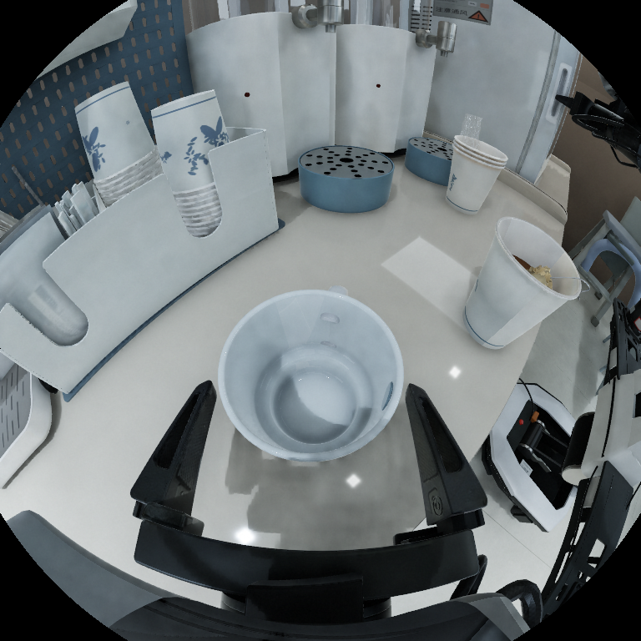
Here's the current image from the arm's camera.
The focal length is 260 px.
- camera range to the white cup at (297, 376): 16.4 cm
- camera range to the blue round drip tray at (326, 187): 25.0 cm
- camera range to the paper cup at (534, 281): 10.7 cm
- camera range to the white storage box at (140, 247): 15.2 cm
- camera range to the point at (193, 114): 12.5 cm
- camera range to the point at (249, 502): 12.5 cm
